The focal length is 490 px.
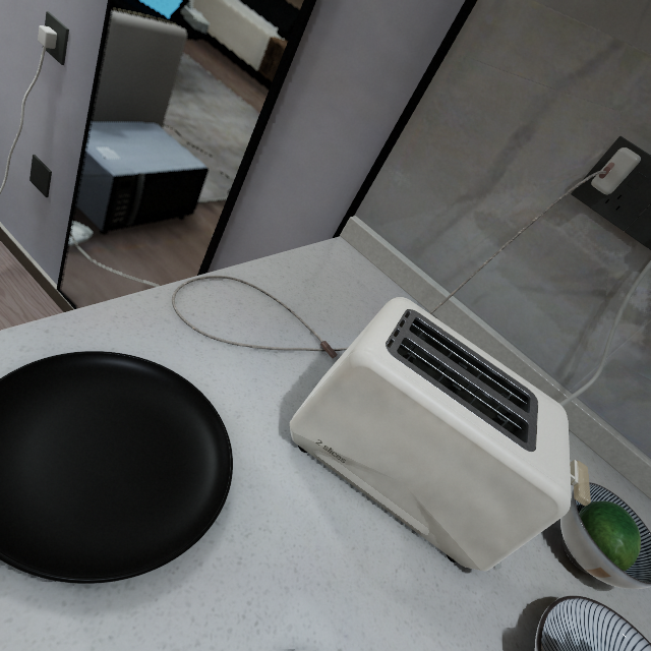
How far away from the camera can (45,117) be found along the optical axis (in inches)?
53.08

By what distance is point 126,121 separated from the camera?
1164 millimetres

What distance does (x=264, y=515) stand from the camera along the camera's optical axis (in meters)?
0.427

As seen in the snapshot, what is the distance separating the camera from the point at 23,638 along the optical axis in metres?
0.297

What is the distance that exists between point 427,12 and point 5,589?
2.771 feet

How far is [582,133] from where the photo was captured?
656 mm

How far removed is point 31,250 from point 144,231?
615mm

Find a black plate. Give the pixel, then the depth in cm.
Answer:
(106, 448), 39.7 cm

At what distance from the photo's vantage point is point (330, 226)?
3.095 feet

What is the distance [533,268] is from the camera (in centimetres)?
73.9

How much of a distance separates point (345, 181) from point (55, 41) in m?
0.884

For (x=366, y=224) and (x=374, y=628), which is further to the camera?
(x=366, y=224)

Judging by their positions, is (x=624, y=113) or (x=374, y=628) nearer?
(x=374, y=628)

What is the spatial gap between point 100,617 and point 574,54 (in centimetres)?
78.1

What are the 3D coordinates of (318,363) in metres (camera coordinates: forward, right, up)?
(0.607, -0.008, -0.047)

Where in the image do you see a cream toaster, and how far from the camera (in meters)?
(486,434), 0.385 meters

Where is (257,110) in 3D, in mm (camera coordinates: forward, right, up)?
(951, -130, 415)

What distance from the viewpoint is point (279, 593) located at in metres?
0.384

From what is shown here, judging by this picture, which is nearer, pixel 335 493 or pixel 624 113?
pixel 335 493
